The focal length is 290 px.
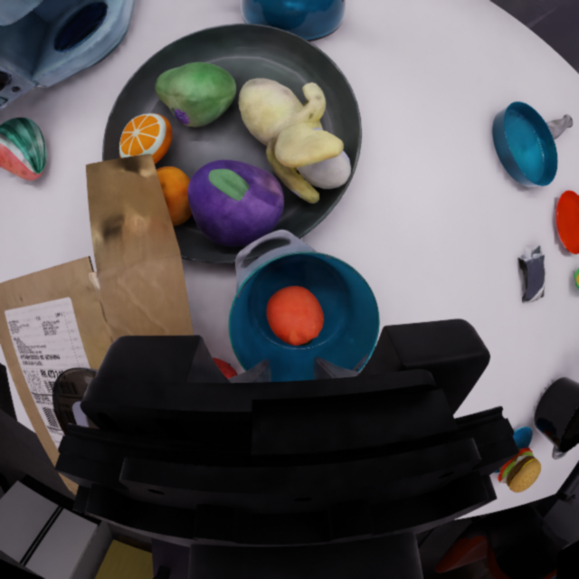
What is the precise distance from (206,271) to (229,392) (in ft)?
0.84

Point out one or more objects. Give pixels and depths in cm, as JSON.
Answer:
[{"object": "purple toy food", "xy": [221, 196], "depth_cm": 20.1}, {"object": "green toy food", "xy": [204, 100], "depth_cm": 20.2}, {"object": "teal frying pan", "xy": [536, 152], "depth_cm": 26.5}]

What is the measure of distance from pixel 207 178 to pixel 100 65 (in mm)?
269

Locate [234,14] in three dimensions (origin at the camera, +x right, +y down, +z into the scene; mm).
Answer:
(-65, -325, 230)

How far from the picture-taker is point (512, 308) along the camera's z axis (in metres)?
0.30

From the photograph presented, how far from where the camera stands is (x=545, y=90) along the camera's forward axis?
0.814 ft

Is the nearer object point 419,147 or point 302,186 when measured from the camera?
point 302,186

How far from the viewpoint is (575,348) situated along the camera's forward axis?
1.060 ft

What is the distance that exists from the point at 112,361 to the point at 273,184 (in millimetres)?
194

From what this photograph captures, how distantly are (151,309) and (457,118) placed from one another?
37.1cm

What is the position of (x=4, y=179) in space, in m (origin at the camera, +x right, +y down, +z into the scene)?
(-0.404, -0.156, 0.248)

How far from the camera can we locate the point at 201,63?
189 millimetres

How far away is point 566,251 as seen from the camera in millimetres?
293

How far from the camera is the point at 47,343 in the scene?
0.549 feet

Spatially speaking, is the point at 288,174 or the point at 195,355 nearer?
the point at 195,355

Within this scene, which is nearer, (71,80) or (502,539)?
(71,80)

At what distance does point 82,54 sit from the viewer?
0.19 meters

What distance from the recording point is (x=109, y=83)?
0.24 metres
